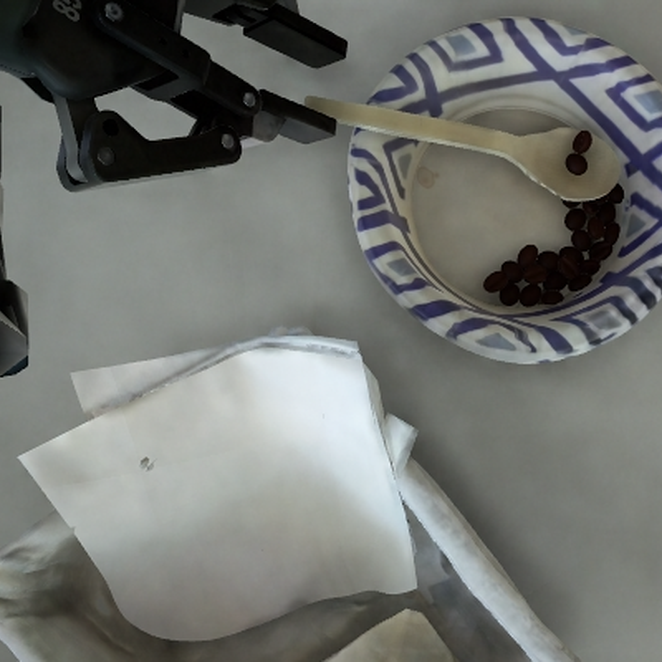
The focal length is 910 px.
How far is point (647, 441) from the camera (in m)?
0.412
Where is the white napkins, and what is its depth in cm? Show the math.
Location: (242, 523)
Edges: (65, 521), (410, 453)
Span in pixels = sqrt((410 - 65)^2 + (521 - 453)^2) = 352 px
Physical span ≈ 11.7 cm
Distance = focal length * physical span / span in pixels = 910 * 11.7 / 352 = 30.2 cm
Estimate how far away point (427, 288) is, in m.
0.379
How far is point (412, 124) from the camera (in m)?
0.386
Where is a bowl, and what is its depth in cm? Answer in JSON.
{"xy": [538, 65], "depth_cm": 40.8}
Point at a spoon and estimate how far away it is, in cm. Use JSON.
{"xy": [599, 179], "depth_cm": 41.5}
